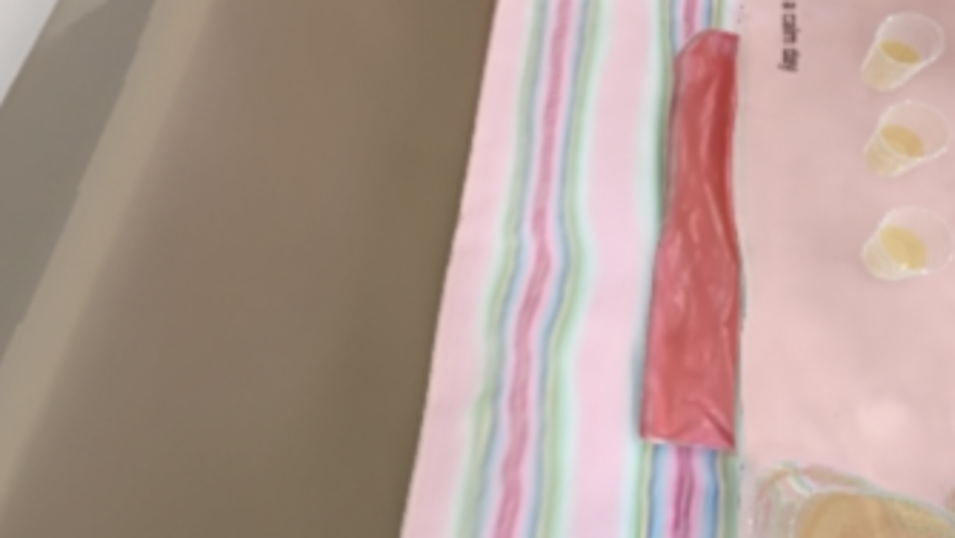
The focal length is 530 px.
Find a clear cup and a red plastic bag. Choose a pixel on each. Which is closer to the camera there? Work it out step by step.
Clear cup: pixel (913, 241), depth ≈ 55.0 cm
Red plastic bag: pixel (693, 213), depth ≈ 61.5 cm
Depths: 55.0 < 61.5
Closer: clear cup
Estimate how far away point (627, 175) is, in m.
0.660
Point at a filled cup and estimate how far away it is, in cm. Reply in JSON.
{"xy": [890, 155], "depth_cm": 55.6}
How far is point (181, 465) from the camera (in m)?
0.372
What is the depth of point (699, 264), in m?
0.597
